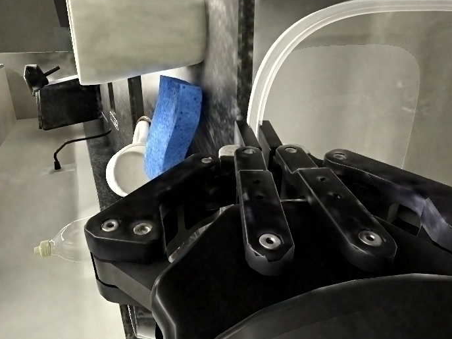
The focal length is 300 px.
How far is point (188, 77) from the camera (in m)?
0.330
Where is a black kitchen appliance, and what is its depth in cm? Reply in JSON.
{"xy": [79, 106], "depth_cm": 140.2}
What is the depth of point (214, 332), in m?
0.062
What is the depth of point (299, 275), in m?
0.074
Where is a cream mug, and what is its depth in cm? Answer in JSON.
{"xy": [100, 9], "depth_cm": 21.9}
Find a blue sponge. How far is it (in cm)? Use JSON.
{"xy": [169, 151], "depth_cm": 30.1}
